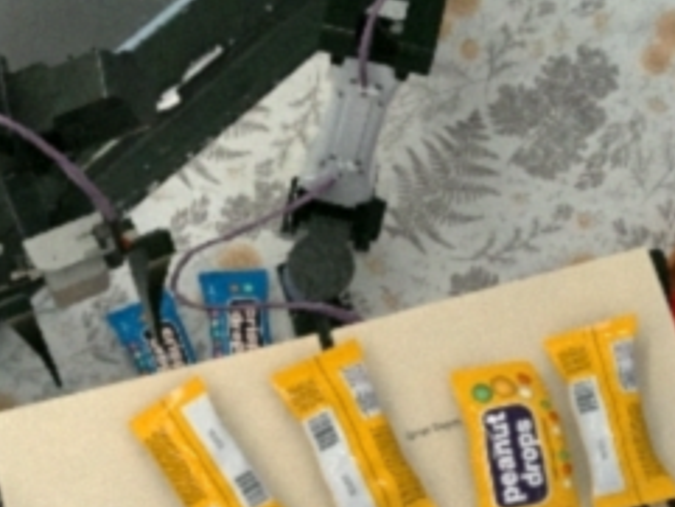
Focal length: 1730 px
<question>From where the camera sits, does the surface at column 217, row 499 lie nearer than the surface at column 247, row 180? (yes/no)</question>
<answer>Yes.</answer>
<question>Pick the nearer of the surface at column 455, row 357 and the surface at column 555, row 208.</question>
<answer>The surface at column 455, row 357.</answer>
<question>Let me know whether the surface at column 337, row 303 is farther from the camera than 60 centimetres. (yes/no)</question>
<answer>Yes.</answer>
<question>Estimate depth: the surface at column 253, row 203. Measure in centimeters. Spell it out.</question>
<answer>One hundred sixty-six centimetres.</answer>
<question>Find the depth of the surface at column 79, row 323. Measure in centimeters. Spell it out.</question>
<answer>One hundred sixty centimetres.</answer>
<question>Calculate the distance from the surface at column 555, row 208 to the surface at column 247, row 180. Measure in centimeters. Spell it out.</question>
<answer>Thirty centimetres.</answer>
